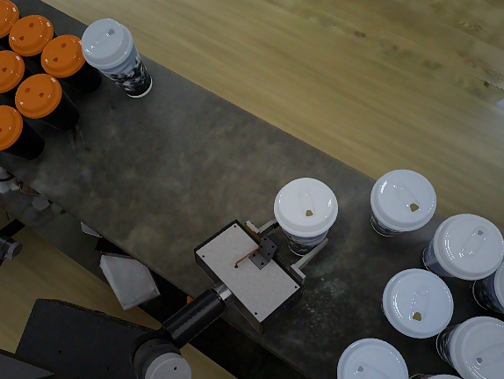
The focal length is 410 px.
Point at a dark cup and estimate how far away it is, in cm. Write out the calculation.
Location: (29, 141)
Edge pixels: (16, 157), (35, 130)
Size in pixels = √((35 - 16)² + (157 - 130)²) = 33 px
True size ≈ 6.4 cm
Distance = focal length · true size / size in pixels = 410 · 6.4 / 33 = 79.5 cm
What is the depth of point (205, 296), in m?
0.561
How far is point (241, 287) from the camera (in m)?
0.571
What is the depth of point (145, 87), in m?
0.813
